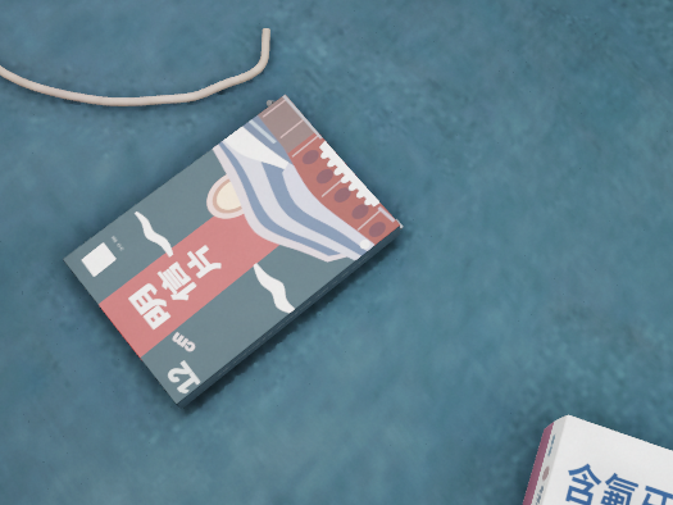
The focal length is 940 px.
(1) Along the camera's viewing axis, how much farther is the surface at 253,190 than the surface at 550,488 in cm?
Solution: 7 centimeters
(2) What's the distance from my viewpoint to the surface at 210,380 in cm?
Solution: 47 centimeters
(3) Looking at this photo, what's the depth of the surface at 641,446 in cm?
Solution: 43 centimeters
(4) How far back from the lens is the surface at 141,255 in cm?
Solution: 48 centimeters
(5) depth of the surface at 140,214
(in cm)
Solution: 49 centimeters
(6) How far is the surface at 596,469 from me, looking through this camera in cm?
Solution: 43 centimeters
